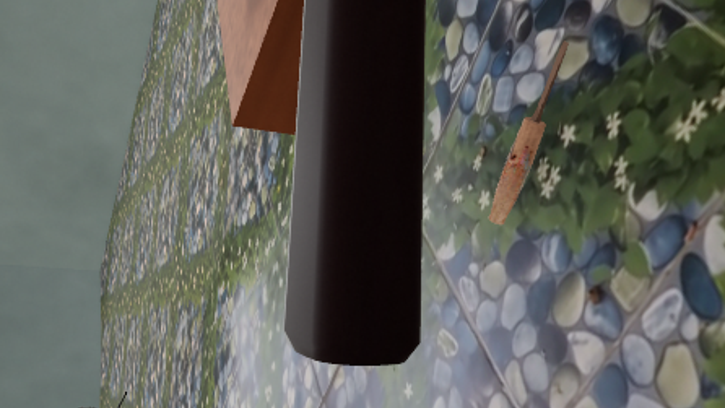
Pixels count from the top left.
Q1. Which has more distance from the camera: point (394, 299) or the chisel located at (517, 156)?
A1. The chisel located at (517, 156)

Q2. How far is point (532, 142) beyond point (254, 49) as seen from the camera?
A2. 596 mm

Q3. Depth of point (332, 88) from the viewer?
A3. 110 mm

Q4. Compared with point (348, 153), is point (499, 221) closer to the camera?
A4. No

Q5. What's the z-distance of point (325, 125) from the camera?
A5. 110 mm

